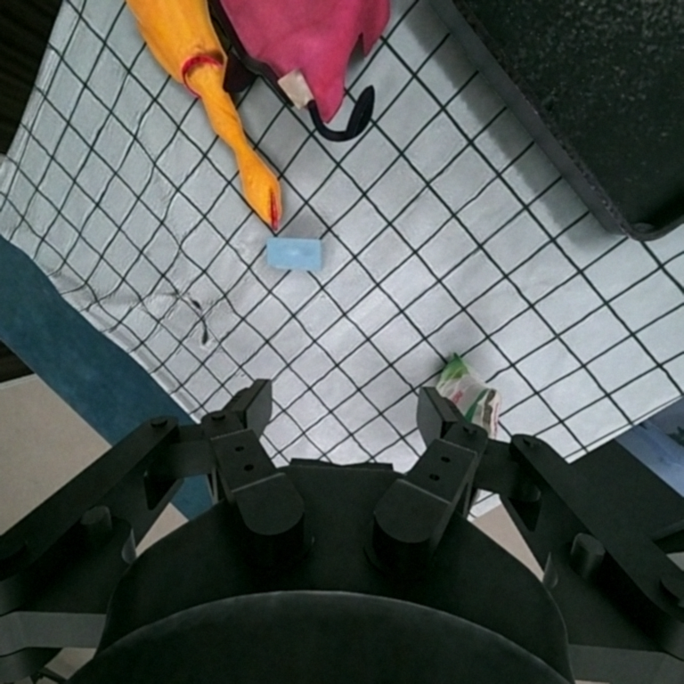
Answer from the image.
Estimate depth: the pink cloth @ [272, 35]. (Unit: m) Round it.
Approximately 0.24m.
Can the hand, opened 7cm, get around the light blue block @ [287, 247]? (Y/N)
Y.
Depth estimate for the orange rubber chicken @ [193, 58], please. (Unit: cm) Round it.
About 26cm from the camera.
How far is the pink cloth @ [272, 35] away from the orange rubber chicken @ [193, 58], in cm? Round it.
Around 7cm.
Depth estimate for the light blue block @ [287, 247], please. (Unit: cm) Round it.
It's about 27cm away.
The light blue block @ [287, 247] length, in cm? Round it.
That's around 5cm.
